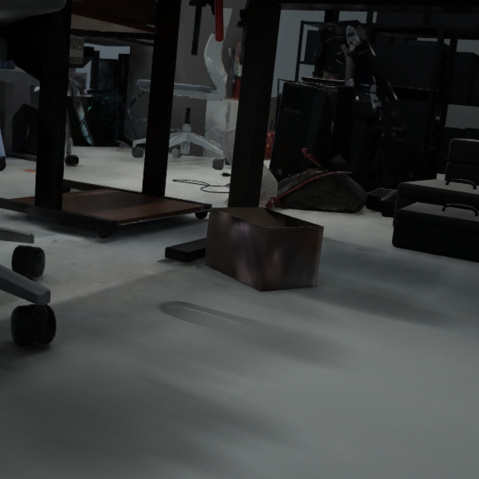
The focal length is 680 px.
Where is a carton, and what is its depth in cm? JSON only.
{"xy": [263, 265], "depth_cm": 143.9}
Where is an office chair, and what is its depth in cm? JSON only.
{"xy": [210, 55], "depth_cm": 372.5}
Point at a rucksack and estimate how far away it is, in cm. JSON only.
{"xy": [318, 188], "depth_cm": 267.3}
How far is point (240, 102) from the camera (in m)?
1.80
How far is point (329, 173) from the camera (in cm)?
271.4
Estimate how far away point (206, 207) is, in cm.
220.9
